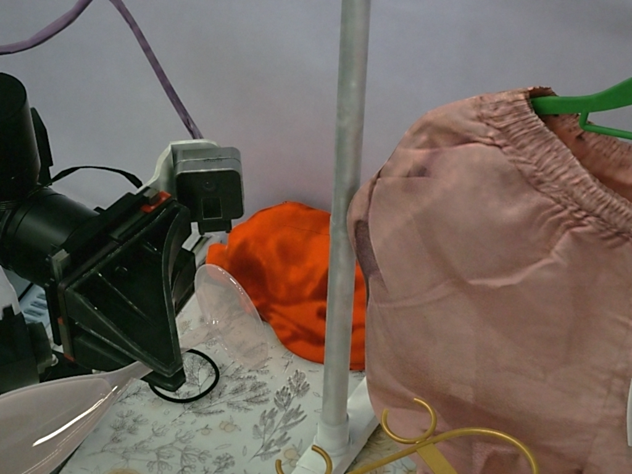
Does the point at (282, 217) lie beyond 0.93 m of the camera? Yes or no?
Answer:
Yes.
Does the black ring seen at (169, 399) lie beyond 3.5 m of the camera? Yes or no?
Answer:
No.
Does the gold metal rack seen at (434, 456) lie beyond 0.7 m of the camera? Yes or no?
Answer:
Yes.
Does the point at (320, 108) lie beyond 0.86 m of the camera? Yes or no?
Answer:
Yes.
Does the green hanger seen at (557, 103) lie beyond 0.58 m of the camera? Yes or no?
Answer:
Yes.
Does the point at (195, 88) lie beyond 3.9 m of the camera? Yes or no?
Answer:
No.
